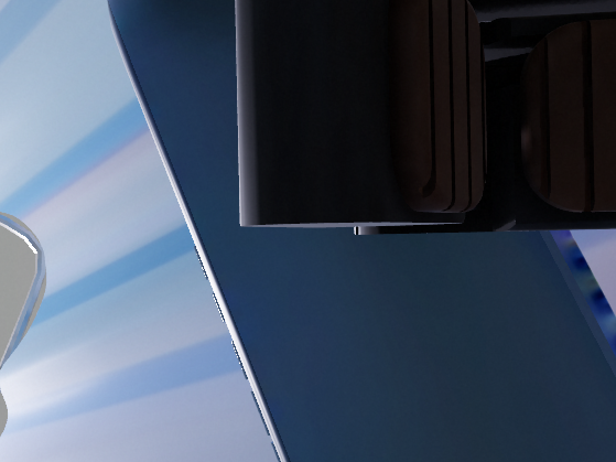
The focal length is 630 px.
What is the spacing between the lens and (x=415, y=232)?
0.213ft

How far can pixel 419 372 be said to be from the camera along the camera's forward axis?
0.117m

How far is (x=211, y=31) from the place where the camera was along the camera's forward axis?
13.3cm

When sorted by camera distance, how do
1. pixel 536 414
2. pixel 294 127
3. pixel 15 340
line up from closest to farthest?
pixel 294 127 → pixel 536 414 → pixel 15 340

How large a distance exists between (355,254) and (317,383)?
2.6 cm

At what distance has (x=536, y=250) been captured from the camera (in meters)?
0.118

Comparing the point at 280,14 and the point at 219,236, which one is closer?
the point at 280,14

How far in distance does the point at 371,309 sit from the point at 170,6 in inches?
3.09

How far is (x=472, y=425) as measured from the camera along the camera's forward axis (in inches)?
4.52

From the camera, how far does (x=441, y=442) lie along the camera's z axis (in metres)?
0.115

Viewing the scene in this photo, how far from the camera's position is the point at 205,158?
0.129 m

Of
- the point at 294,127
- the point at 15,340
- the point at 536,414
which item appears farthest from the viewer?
the point at 15,340

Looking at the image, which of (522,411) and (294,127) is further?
(522,411)

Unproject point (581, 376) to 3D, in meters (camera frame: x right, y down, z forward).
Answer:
(0.048, 0.025, 0.113)

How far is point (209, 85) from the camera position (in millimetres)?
132

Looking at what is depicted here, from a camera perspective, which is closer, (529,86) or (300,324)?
(529,86)

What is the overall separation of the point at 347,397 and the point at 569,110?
7.4 centimetres

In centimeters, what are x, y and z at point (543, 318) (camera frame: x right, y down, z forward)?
(4.2, 1.6, 11.6)

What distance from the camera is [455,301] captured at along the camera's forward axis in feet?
0.388

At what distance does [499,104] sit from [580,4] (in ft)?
0.059

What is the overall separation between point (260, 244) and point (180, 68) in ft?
0.138

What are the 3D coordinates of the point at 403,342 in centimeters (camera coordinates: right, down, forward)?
(1.8, 2.1, 11.8)
